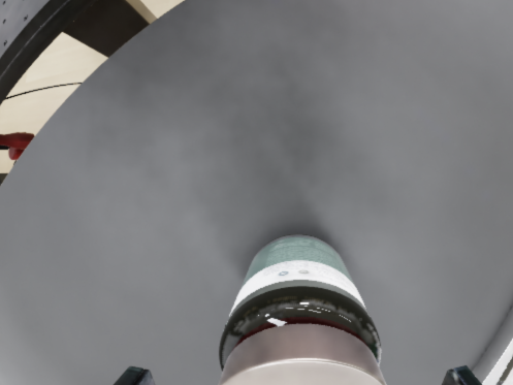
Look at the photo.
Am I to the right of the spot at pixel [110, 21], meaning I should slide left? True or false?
True.

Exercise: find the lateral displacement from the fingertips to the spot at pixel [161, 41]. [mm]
95 mm to the left, approximately.

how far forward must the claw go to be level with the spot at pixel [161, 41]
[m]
Roughly 0.103 m.

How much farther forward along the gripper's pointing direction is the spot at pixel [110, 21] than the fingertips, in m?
About 0.187 m, forward only.

